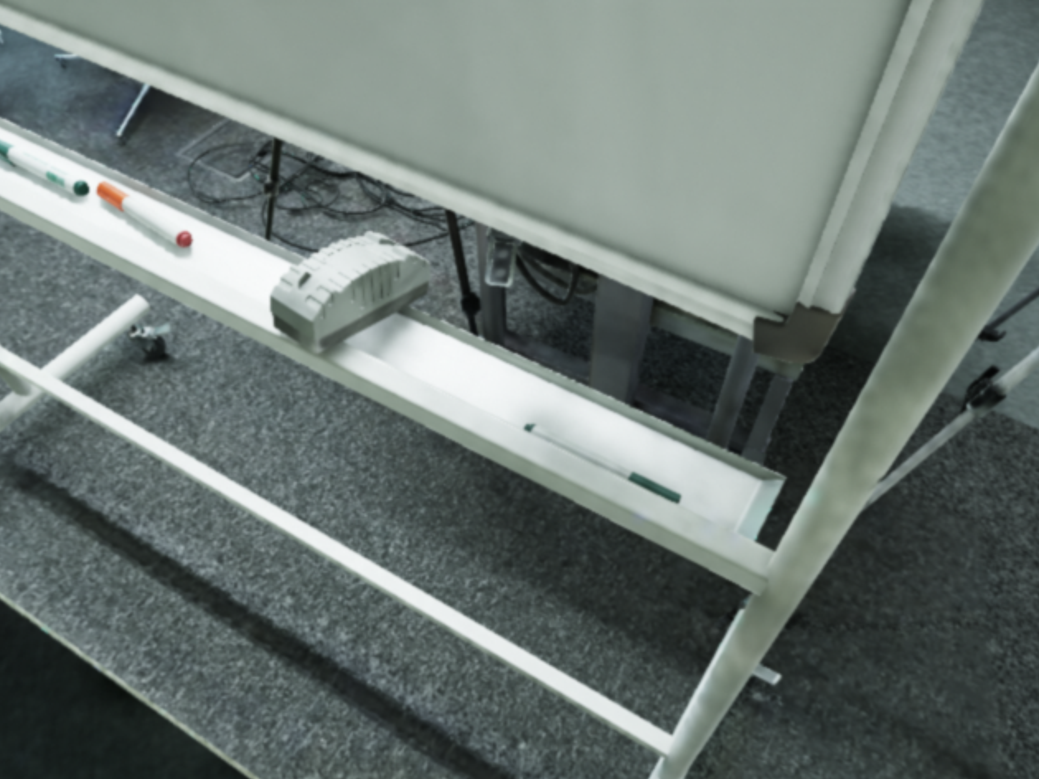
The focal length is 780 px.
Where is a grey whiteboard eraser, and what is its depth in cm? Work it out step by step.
Pixel: (355, 273)
Endpoints: (274, 326), (411, 252)
Size in the image = √((411 - 274)² + (326 - 252)²) = 156 px
Physical size ≈ 13.4 cm
Distance from the camera = focal length × physical size / size in the image = 780 × 13.4 / 156 = 67.0 cm
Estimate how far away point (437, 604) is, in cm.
104.1
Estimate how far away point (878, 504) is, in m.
1.384
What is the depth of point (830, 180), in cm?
33.0
